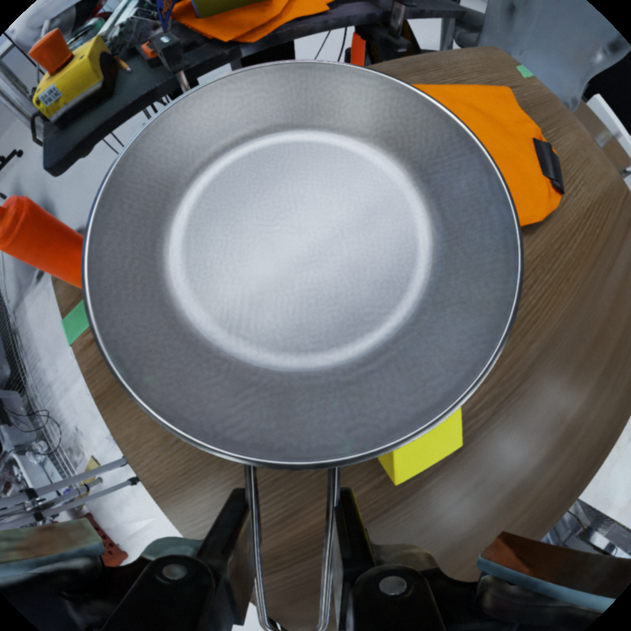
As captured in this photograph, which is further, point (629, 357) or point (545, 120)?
point (545, 120)

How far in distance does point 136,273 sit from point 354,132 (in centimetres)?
9.5

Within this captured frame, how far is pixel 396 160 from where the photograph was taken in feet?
0.313

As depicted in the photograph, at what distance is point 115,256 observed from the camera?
0.246ft

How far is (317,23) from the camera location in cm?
18.8

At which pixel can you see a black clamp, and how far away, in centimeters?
(158, 43), 12.8 centimeters

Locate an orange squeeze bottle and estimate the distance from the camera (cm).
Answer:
(26, 231), 9.4 cm

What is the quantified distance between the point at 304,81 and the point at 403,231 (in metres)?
0.071

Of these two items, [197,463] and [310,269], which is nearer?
[310,269]

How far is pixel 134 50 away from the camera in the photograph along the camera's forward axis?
188 mm

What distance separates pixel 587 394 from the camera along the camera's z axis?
0.160m

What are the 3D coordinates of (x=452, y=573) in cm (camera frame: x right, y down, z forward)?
(10.6, 19.9, 14.0)

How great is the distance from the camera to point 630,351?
0.541 feet

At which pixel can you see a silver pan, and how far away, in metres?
(390,233), 0.093 metres

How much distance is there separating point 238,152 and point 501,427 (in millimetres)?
219

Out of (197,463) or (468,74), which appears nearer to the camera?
(197,463)

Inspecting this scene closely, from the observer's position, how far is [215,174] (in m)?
0.096

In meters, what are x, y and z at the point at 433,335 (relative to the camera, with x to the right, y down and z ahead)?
(0.034, 0.006, 0.079)

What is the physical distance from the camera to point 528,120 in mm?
183

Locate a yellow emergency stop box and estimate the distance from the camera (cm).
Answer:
[89, 84], 14.5 cm

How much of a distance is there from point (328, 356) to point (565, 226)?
259 millimetres
